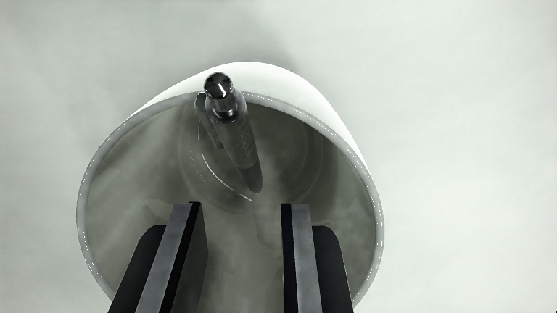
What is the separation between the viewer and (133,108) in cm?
20.0

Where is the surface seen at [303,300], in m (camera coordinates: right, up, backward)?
(0.005, -0.028, -0.075)

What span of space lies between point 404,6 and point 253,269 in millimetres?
137

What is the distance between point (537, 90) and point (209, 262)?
179 mm

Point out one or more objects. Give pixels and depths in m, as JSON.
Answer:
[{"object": "grey ballpoint pen", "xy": [236, 133], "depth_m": 0.092}]

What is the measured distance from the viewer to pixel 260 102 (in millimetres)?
98

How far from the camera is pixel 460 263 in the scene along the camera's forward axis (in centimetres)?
23.5

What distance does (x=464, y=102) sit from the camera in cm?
19.6

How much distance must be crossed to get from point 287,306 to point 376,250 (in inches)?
1.89

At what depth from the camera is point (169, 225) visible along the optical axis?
0.092 meters

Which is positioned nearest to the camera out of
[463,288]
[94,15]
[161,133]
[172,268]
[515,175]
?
[172,268]

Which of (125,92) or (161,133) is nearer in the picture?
(161,133)

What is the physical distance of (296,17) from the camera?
0.181 m

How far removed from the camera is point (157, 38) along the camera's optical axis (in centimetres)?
18.6

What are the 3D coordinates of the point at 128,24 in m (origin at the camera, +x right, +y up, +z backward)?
(-0.072, 0.063, -0.184)

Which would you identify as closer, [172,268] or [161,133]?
[172,268]

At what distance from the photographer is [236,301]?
0.151 metres

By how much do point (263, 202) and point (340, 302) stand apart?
0.127 m
